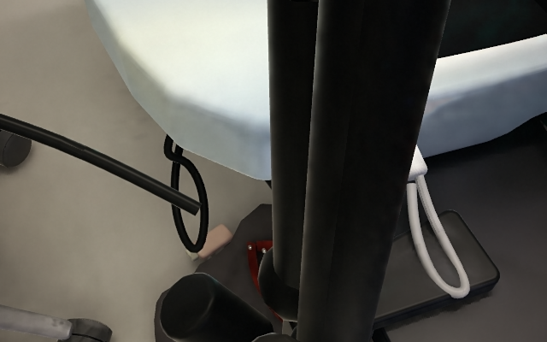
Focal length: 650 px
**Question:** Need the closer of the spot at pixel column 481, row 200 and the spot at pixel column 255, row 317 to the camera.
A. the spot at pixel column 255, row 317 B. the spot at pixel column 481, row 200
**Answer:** A

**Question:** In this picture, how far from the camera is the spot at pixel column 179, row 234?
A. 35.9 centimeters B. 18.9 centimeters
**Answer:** A

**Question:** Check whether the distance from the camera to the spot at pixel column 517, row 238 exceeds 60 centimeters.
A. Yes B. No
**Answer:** B

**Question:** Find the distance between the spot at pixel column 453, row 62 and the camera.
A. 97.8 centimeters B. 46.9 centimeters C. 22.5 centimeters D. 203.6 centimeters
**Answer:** C

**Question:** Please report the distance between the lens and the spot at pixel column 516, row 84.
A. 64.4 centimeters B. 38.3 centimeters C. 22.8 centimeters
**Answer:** C

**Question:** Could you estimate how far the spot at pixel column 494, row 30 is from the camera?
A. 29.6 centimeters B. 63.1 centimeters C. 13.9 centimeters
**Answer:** A

